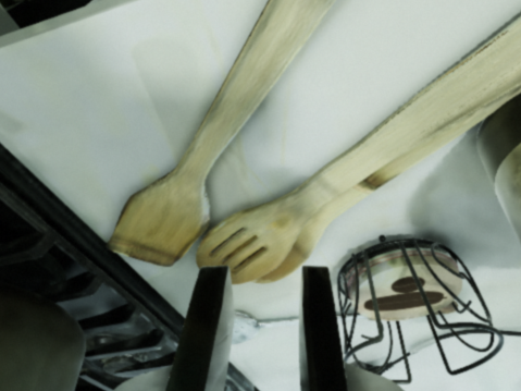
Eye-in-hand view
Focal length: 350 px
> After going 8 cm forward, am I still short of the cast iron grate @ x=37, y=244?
Yes
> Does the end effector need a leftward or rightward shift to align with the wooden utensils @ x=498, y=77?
Looks like right.
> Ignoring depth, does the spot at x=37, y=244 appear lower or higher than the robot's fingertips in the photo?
The spot at x=37, y=244 is higher in the photo.
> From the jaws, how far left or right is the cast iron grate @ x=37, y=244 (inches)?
Probably 6.8 in to the left.
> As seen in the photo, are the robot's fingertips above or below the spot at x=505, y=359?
In the photo, the robot's fingertips are above the spot at x=505, y=359.
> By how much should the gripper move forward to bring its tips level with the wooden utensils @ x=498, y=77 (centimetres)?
That'd be 12.9 cm.
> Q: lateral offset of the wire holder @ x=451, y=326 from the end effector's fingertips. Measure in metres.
Just about 0.120 m to the right.
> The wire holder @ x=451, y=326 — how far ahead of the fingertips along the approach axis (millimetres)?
Roughly 84 mm ahead of the tips.
